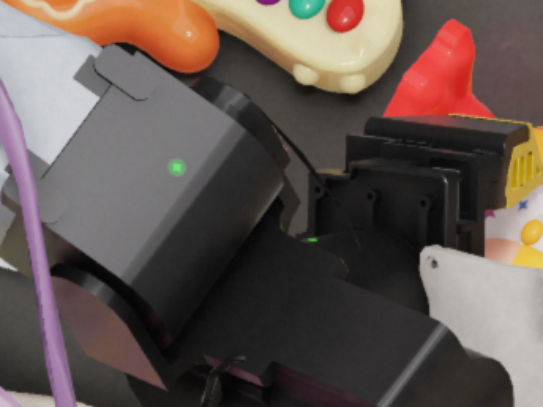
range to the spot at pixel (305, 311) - 5.7 feet
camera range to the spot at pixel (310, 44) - 6.7 feet
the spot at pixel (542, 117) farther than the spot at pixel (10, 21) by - 1.1 feet
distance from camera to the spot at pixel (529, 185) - 6.2 feet
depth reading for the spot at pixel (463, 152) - 6.1 feet
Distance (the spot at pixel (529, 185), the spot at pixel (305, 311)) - 0.6 feet
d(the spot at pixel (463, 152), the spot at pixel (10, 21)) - 0.7 feet
